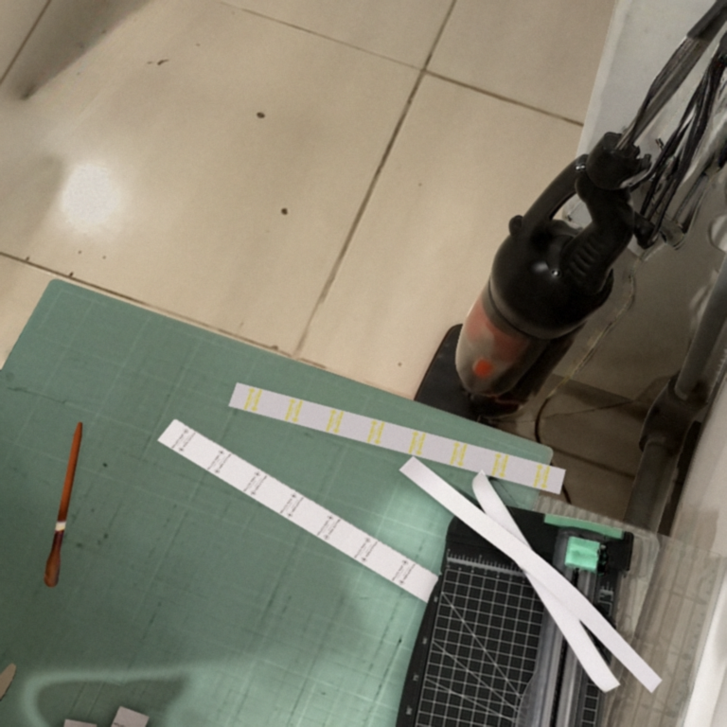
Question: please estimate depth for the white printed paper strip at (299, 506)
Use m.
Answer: 1.53

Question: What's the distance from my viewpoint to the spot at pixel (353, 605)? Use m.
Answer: 1.50

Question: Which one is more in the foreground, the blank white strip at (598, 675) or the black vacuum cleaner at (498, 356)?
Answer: blank white strip

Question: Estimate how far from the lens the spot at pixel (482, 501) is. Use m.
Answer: 1.53

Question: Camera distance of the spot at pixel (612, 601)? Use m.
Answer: 1.50

